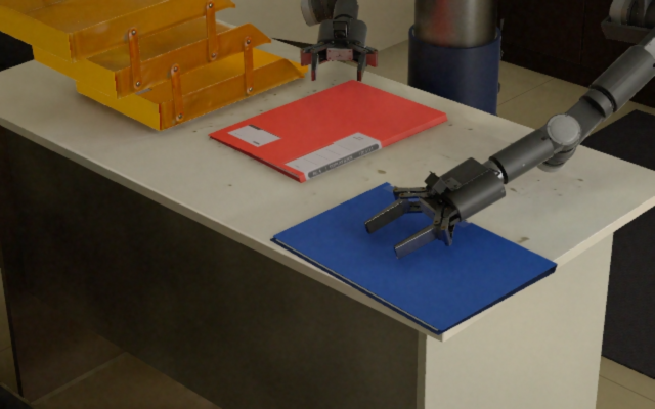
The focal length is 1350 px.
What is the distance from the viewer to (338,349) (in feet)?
6.925

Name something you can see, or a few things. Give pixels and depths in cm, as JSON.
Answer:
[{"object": "red folder", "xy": [357, 133], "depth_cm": 233.0}]

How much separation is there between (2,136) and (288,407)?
796 millimetres

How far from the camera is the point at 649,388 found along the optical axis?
291.0 centimetres

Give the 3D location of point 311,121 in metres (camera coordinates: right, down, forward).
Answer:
(-0.028, -0.147, 2.384)

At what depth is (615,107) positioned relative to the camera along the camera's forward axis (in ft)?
6.963

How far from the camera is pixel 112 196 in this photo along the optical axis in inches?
94.78

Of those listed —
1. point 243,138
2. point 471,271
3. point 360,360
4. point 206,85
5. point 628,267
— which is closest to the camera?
point 471,271

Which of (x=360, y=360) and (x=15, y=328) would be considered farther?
(x=15, y=328)

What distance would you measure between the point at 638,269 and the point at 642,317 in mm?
219

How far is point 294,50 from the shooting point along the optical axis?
270.3 cm

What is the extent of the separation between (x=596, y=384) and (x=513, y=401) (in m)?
0.271

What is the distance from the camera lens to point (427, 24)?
2.558 m

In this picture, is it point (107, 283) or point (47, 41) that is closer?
point (47, 41)

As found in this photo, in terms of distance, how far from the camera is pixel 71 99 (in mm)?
2499

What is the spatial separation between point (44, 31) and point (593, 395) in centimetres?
112.0

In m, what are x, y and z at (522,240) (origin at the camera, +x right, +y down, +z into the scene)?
(0.291, 0.054, 2.020)

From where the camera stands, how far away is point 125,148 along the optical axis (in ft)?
7.587
